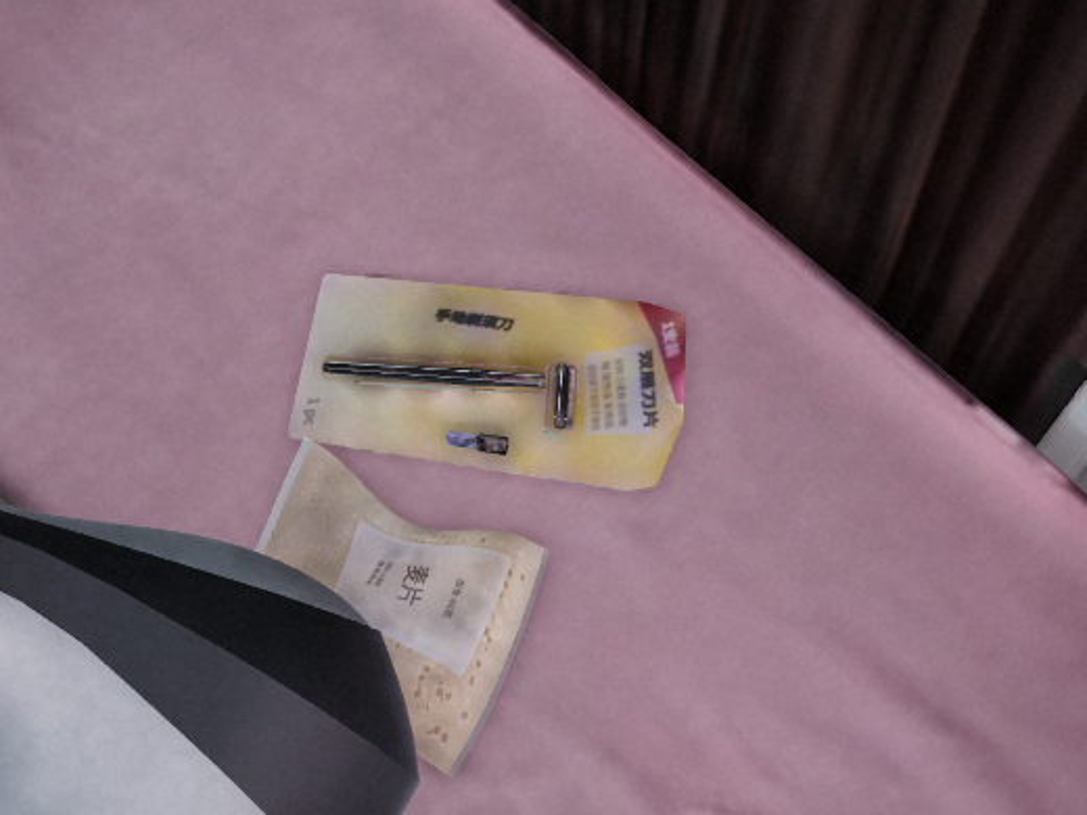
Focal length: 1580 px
length estimate for the yellow razor package at (x=621, y=360)	19 centimeters
